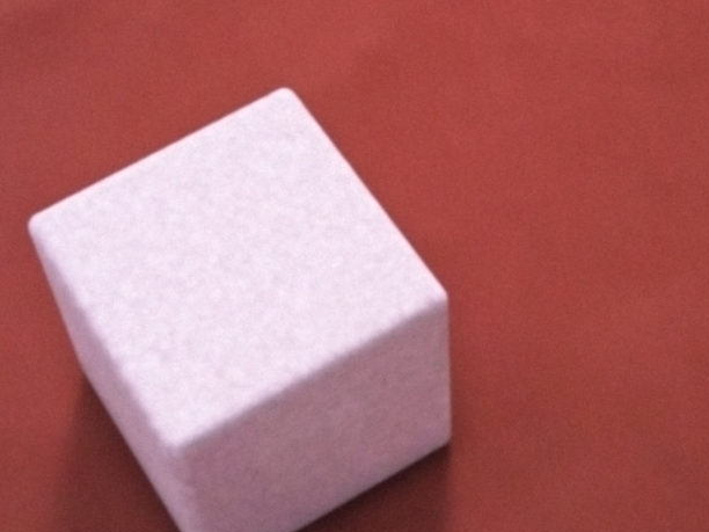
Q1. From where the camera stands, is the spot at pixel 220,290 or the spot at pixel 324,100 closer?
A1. the spot at pixel 220,290

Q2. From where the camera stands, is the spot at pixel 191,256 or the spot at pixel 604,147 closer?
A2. the spot at pixel 191,256

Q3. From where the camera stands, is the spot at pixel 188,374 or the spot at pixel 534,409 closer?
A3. the spot at pixel 188,374

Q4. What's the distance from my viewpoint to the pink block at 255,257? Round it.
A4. ~33 centimetres

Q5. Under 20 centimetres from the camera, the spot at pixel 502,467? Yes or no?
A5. no

